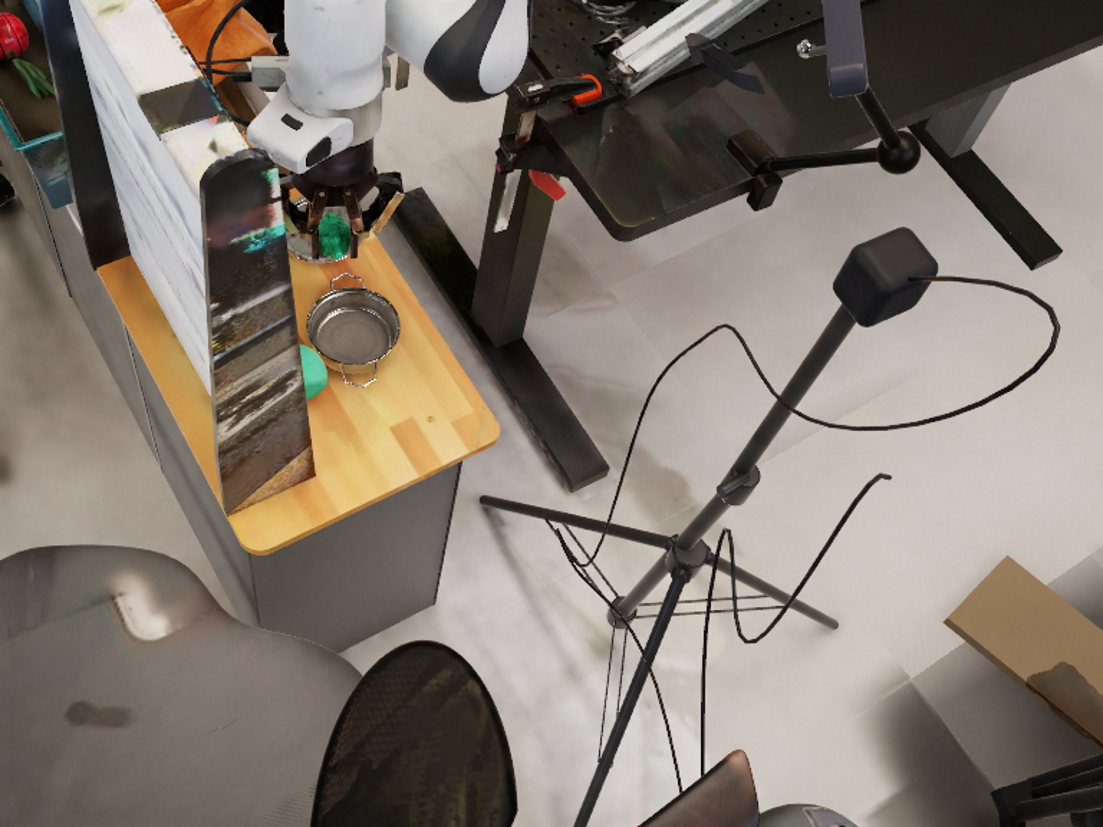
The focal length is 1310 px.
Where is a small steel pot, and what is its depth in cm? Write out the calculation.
Location: (339, 340)
Edge pixels: (316, 301), (387, 357)
Apparent size = sqrt((387 - 316)^2 + (357 - 301)^2) = 90 px
True size: about 9.9 cm
Distance from the camera = focal length * true size / apparent size = 1310 * 9.9 / 90 = 144.1 cm
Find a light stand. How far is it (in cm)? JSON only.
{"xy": [871, 270], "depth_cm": 99.0}
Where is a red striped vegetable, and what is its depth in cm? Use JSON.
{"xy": [9, 25], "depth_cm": 136.7}
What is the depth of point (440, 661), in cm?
106.4
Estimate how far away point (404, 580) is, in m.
1.742
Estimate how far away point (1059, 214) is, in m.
2.455
